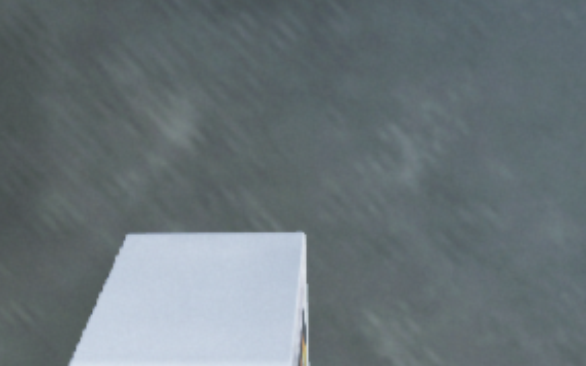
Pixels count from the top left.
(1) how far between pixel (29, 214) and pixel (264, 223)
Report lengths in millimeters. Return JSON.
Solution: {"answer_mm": 41}
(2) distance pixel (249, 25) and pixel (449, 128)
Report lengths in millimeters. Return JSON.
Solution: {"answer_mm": 39}
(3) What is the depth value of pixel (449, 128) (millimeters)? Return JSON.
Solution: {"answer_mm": 232}
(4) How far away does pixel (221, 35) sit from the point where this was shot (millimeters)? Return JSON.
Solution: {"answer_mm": 229}
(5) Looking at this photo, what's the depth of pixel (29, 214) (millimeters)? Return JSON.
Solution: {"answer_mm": 238}
